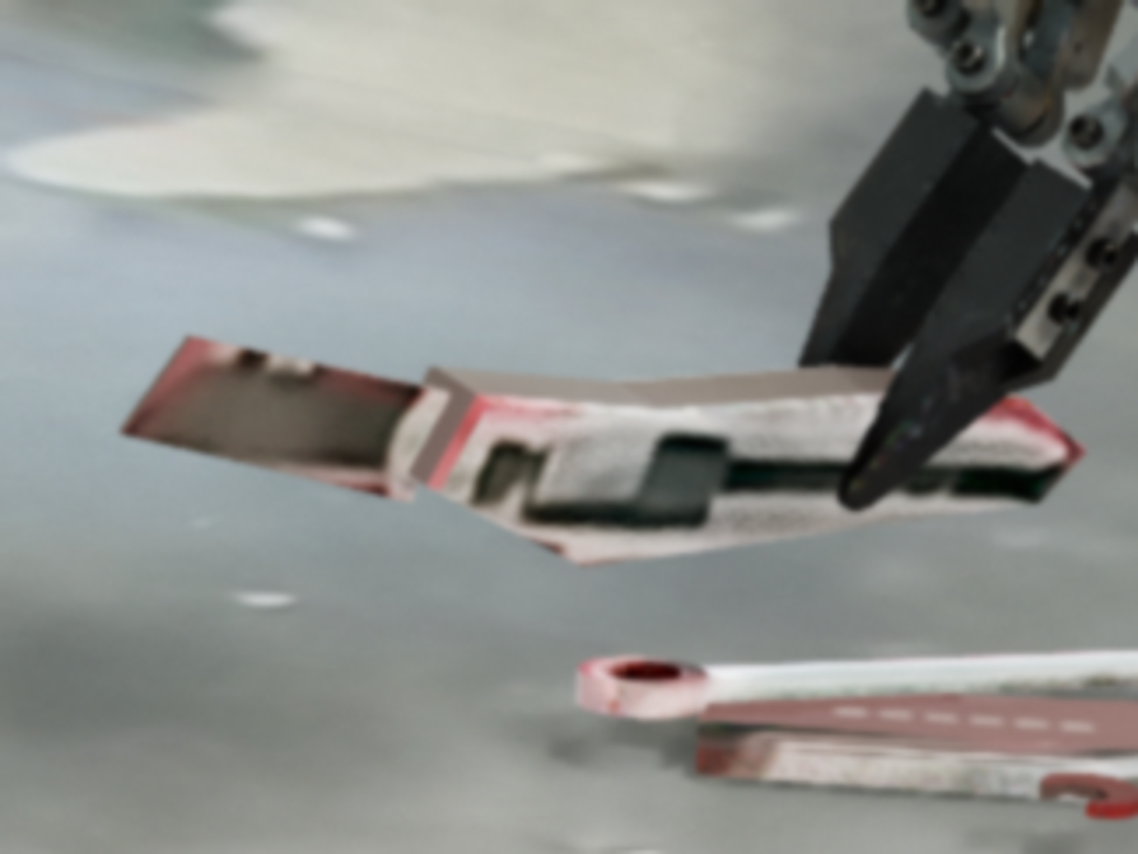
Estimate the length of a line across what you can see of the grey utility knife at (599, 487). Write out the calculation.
True size ≈ 2.7 cm
Endpoints: (596, 563), (604, 382)
Apparent size = √((604 - 596)² + (563 - 382)²) = 181 px
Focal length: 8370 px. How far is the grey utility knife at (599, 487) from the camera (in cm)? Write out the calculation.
Depth = focal length · true size / apparent size = 8370 · 2.7 / 181 = 124.9 cm
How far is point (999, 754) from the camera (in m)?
1.50
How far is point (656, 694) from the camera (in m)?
1.50
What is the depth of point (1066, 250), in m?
1.26
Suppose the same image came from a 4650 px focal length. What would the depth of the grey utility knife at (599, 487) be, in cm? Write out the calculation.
Depth = focal length · true size / apparent size = 4650 · 2.7 / 181 = 69.4 cm
